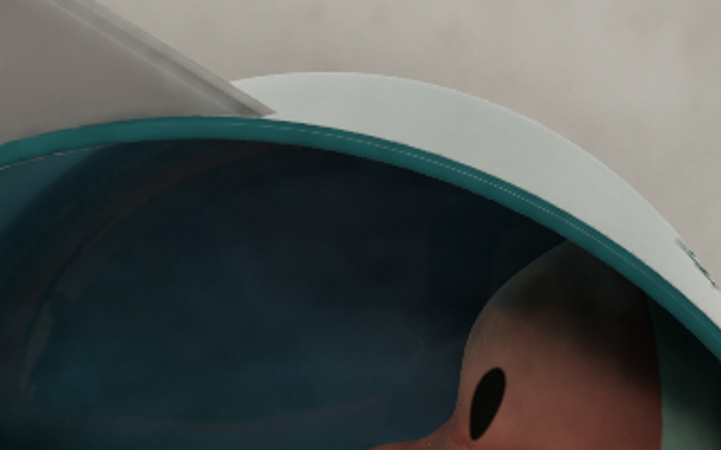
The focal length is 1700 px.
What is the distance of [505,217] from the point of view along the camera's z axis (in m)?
0.213

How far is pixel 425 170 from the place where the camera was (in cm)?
13.3

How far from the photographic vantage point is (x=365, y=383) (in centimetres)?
21.9

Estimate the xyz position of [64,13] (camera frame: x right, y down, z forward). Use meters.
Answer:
(-0.023, -0.017, 0.135)

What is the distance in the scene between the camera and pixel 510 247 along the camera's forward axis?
213mm

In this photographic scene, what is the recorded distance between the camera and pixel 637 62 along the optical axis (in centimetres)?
23.3

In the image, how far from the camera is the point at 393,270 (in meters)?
0.216

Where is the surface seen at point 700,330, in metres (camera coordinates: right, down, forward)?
(0.027, 0.008, 0.132)

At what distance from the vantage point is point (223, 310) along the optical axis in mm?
220

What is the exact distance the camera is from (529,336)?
0.580 feet

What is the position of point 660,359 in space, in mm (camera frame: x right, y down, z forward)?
(30, 14, 169)

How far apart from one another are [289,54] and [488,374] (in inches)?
2.89

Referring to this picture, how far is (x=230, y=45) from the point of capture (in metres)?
0.236

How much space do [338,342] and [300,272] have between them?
10 mm
